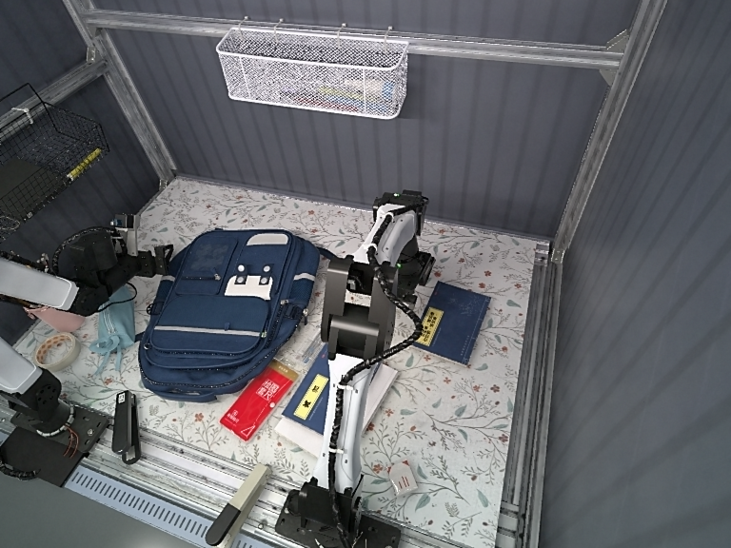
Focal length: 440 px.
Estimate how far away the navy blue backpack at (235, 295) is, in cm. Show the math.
True size ~ 45.1 cm
Edges: (185, 401), (268, 229)
Size in the image = sqrt((268 - 185)**2 + (401 - 229)**2) = 191 px
Depth = focal length * true size / size in the image = 440 * 45.1 / 191 = 103.9 cm
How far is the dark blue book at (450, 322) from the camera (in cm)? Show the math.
True size ~ 12.5 cm
Edges: (423, 313), (479, 332)
Size in the image = sqrt((479 - 423)**2 + (332 - 313)**2) = 59 px
Depth = focal length * true size / size in the image = 440 * 12.5 / 59 = 93.2 cm
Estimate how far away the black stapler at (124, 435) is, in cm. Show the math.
True size ~ 14.3 cm
Edges: (121, 392), (127, 465)
Size in the image = sqrt((127 - 121)**2 + (465 - 392)**2) = 73 px
Depth = focal length * true size / size in the image = 440 * 14.3 / 73 = 86.2 cm
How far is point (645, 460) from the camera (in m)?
0.38
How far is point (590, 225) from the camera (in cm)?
85.8
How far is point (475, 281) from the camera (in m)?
1.03
